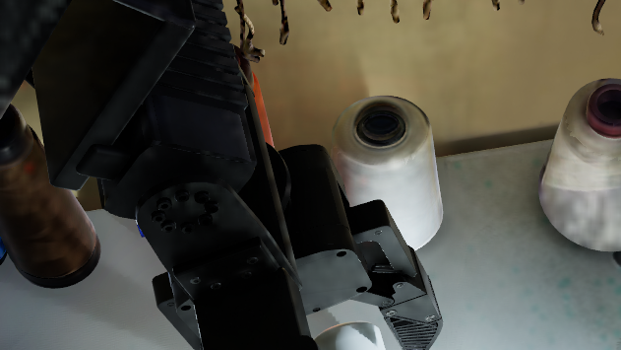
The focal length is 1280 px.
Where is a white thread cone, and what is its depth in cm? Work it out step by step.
Position in the image: (591, 203)
Edge pixels: (586, 84), (619, 251)
Span in pixels = √((619 − 586)² + (251 − 84)²) = 170 px
Real span ≈ 9.7 cm
Distance from the camera = focal length × real span ÷ span in pixels = 1280 × 9.7 ÷ 170 = 73.0 cm
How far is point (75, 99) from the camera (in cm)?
41.7
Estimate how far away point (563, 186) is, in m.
0.711
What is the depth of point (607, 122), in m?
0.670
